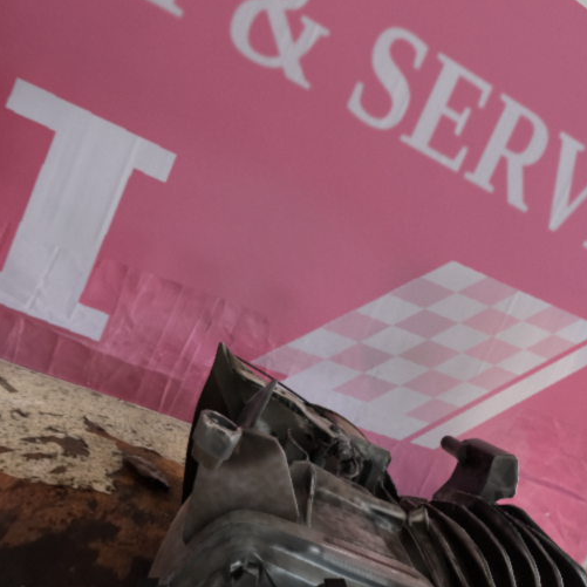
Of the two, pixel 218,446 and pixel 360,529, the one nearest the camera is pixel 218,446.
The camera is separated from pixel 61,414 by 45.1cm.
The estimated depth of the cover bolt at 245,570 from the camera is 14.1cm.
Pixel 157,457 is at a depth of 45.9cm.
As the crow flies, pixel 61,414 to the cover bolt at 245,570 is 42.2cm.
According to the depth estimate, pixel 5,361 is 51.0cm from the camera.
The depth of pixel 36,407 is 44.0cm.
